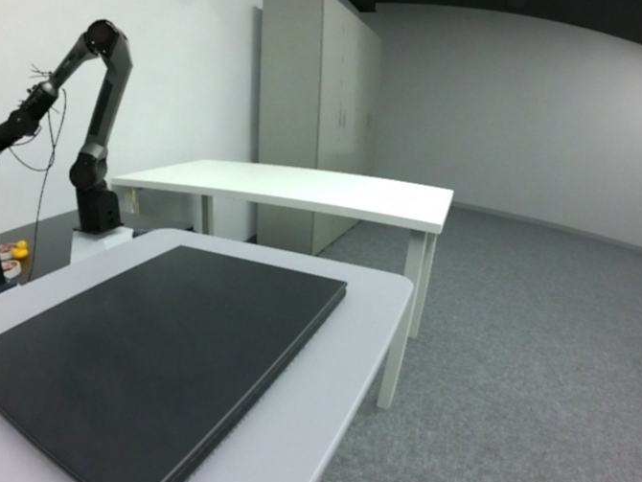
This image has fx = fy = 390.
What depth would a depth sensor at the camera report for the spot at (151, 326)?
302 millimetres
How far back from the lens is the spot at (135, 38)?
1535 millimetres
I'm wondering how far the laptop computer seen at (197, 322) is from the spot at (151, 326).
40 millimetres
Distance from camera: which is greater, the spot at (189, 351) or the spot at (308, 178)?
The spot at (308, 178)
